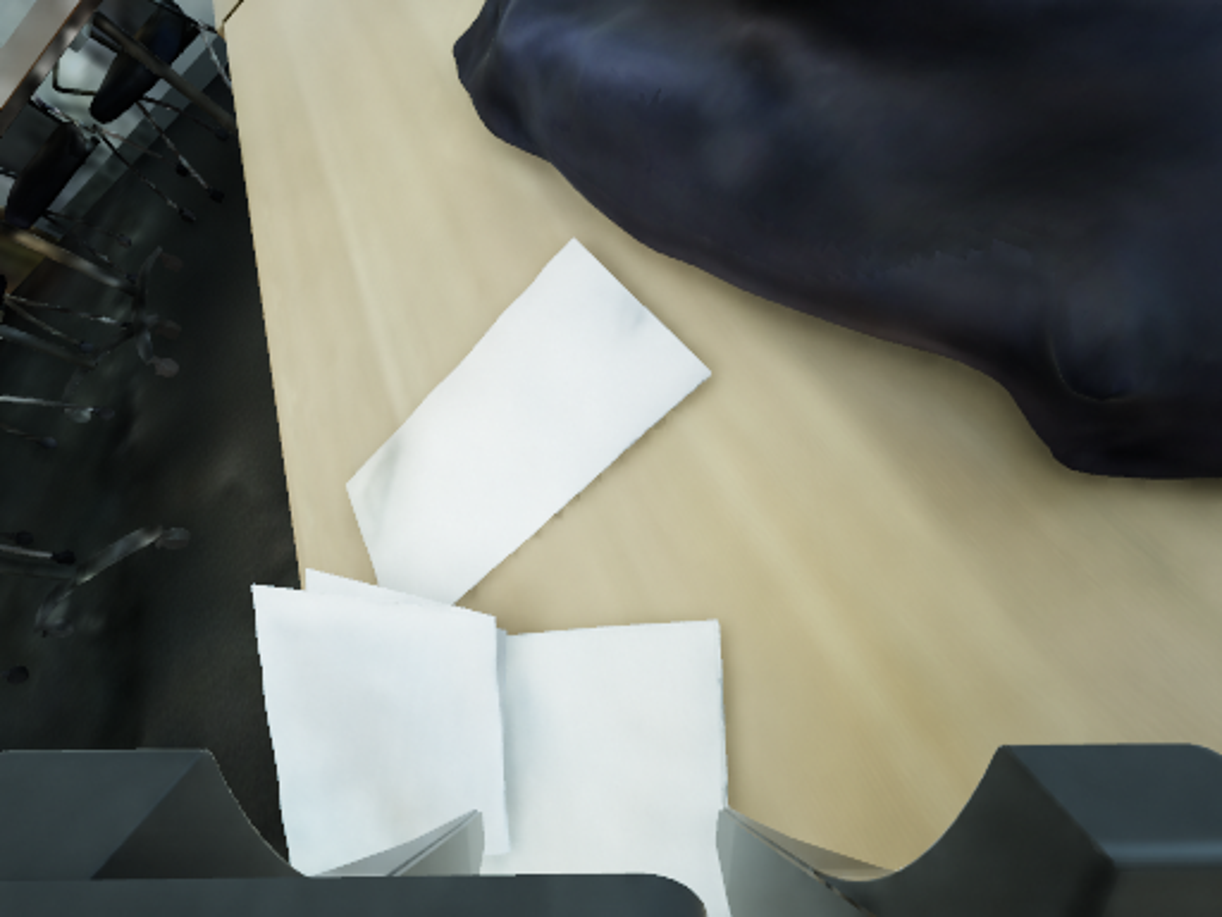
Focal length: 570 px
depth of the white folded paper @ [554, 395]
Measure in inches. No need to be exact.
11

